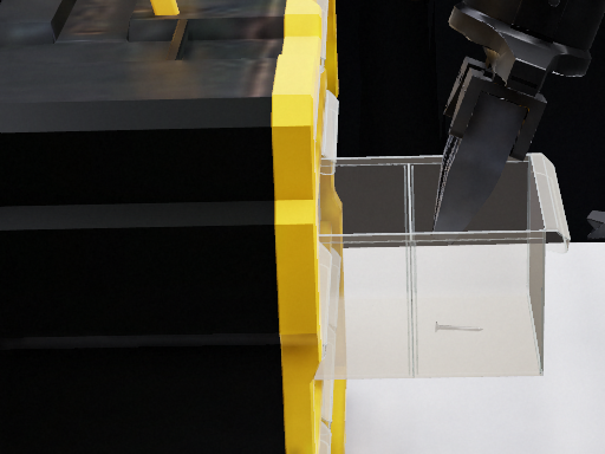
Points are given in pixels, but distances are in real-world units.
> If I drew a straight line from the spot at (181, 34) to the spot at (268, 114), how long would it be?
Close to 4.4 inches.
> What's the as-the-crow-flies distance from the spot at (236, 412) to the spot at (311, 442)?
Looks like 1.4 inches.
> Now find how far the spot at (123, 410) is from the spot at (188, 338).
~1.8 inches
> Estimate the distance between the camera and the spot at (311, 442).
Roughly 36.5 inches from the viewpoint.
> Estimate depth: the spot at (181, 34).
About 38.4 inches from the camera.
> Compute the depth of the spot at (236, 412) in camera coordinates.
Its depth is about 36.4 inches.
